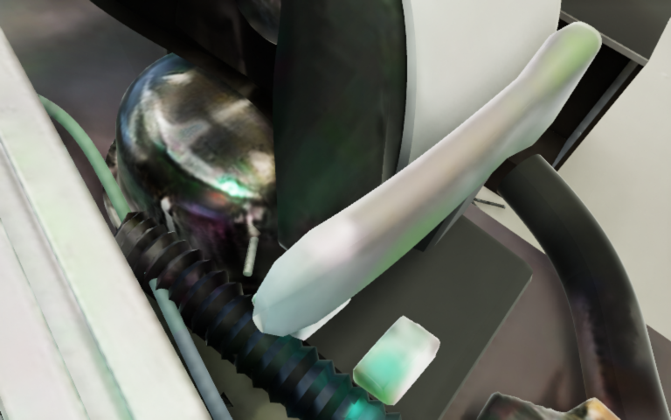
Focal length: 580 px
Between the point at (487, 15) and the point at (273, 178), the one that lies farther from the camera is the point at (273, 178).
Relative to the camera, the point at (570, 361) sits at a depth of 9.3 inches.
From the camera, the point at (31, 65) is more distant than the point at (213, 84) by 1.9 inches.
Measured from the camera, the point at (377, 101) is 4.5 inches away.
The estimated depth of the point at (520, 220) from the camera is 50.1 inches.
